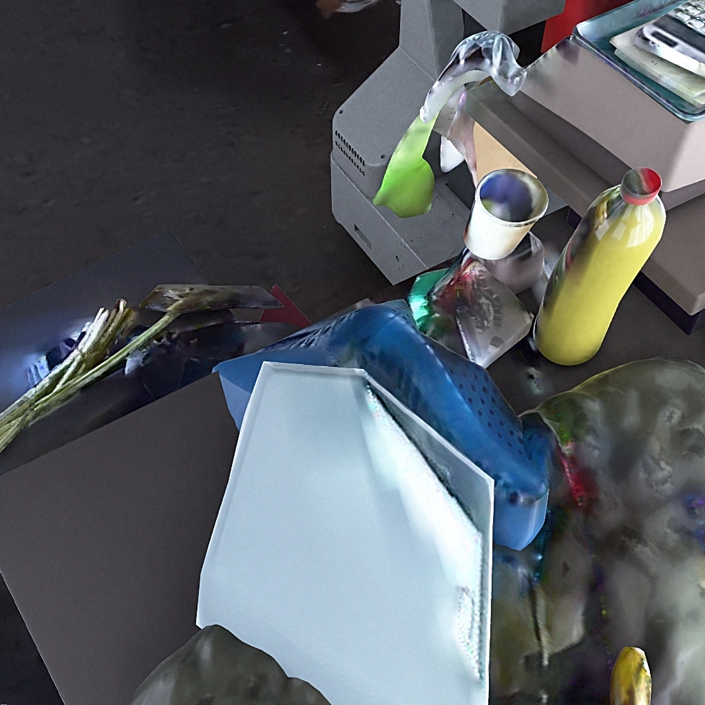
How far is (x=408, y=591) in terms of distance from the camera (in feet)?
3.01

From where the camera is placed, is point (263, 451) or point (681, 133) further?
point (681, 133)

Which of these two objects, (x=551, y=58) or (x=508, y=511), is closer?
(x=508, y=511)

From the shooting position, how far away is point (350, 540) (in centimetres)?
95.3

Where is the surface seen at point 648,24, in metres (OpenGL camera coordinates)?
(0.349, 0.387, -1.159)

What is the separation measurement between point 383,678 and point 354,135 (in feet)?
5.31

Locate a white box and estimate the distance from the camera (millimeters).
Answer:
[344,510], 974 millimeters

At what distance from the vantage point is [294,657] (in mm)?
896

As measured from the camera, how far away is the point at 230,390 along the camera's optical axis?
45.70 inches

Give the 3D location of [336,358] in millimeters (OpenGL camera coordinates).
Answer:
(-18, -7, -1116)

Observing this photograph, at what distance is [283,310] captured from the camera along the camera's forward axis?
185.3 cm

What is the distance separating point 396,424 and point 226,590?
250 mm

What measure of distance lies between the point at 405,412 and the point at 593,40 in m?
0.52

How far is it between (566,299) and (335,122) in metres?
1.33

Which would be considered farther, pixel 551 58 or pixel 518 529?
pixel 551 58

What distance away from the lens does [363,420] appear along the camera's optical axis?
1.04 m

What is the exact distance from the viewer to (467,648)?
87.7 cm

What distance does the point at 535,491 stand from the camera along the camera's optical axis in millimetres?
998
